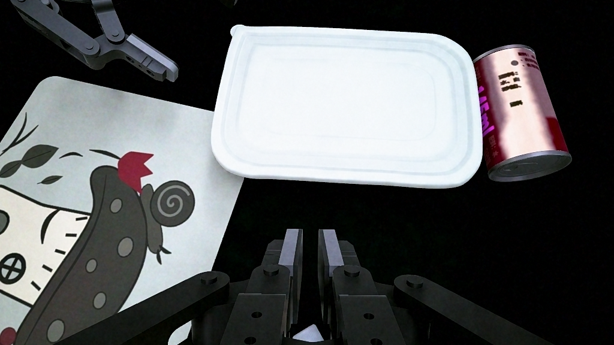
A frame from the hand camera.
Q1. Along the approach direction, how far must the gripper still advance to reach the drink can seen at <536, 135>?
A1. 9.6 cm

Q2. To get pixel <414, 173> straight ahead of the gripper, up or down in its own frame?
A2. Up

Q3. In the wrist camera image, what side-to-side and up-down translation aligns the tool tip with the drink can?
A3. 14.8 cm to the right, 4.1 cm up

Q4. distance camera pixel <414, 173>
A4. 23.9 cm

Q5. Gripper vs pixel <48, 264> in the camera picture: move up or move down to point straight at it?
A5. Down

